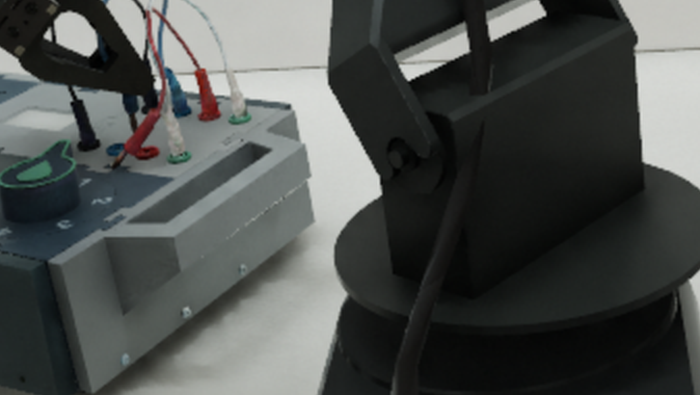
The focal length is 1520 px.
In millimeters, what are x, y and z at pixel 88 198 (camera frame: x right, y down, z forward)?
(-140, 0, 832)

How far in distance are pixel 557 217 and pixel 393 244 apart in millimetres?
52

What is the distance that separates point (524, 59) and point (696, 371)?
10.6cm

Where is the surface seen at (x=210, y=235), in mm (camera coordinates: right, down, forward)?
(-71, 20, 795)

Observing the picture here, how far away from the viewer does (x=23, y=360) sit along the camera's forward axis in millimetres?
793

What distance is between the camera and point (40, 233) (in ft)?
2.622

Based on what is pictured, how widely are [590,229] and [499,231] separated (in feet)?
0.141

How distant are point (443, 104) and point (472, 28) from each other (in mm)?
26

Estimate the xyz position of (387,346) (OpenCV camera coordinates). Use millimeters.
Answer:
(12, 46, 476)

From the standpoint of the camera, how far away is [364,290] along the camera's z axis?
18.24 inches

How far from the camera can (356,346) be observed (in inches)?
18.88

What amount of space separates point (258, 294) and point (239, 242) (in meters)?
0.035

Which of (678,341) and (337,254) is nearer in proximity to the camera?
(678,341)

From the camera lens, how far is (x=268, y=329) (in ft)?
2.794

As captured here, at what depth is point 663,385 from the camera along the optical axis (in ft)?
1.432

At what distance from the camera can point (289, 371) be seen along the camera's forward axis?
0.808 m

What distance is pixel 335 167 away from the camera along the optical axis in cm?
104.1

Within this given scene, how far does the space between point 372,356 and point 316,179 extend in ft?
1.833

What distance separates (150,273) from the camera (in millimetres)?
786

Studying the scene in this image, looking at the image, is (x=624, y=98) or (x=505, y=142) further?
(x=624, y=98)
